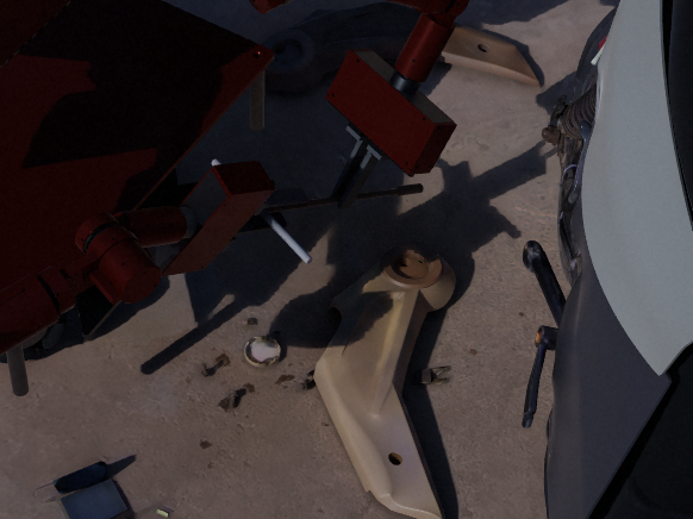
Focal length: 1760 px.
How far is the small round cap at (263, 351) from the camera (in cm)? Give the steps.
Physical size ≈ 4.8 cm
Edge pixels: (244, 351), (280, 351)
Size in the image = 280 − 244 = 36 px
Depth = focal length × physical size ÷ size in the image = 1760 × 4.8 ÷ 36 = 234.7 cm
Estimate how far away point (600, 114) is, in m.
1.833
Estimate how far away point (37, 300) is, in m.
1.858
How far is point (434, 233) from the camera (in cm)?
245.3
